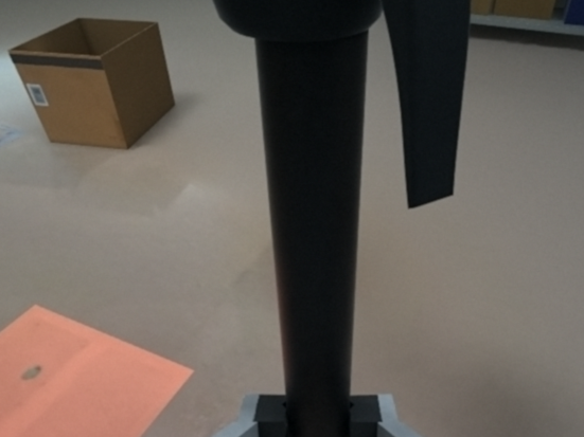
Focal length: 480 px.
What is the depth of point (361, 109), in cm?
8.9
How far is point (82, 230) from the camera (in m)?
1.267
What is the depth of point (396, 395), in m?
0.886
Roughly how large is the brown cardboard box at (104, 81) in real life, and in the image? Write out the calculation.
True size ≈ 48.0 cm
Edge pixels: (37, 113), (165, 54)
Size in pixels = sqrt((165 - 37)^2 + (113 - 54)^2) = 141 px
